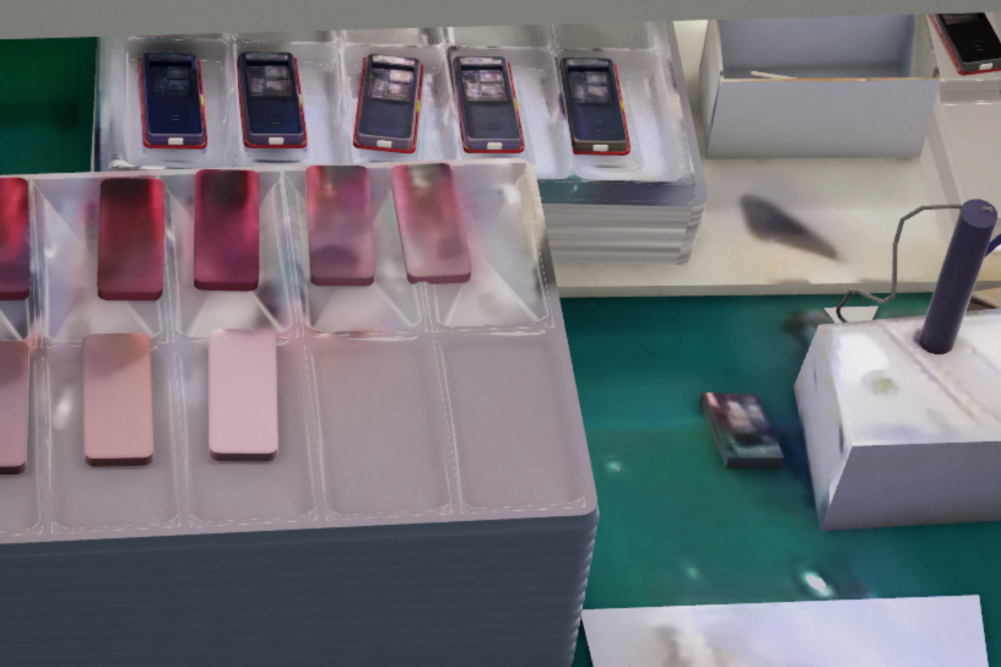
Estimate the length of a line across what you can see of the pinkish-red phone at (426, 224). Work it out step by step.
Actual size ≈ 5.0 cm
Endpoints: (398, 229), (462, 218)
Apparent size = √((462 − 398)² + (229 − 218)²) = 65 px
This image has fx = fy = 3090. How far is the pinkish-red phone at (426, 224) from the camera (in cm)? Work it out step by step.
Distance from the camera = focal length × actual size ÷ apparent size = 3090 × 5.0 ÷ 65 = 237.7 cm
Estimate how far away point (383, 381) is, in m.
2.250
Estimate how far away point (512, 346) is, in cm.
228.1
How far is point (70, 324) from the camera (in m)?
2.263
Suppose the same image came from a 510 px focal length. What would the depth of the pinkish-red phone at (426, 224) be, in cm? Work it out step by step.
Distance from the camera = focal length × actual size ÷ apparent size = 510 × 5.0 ÷ 65 = 39.2 cm
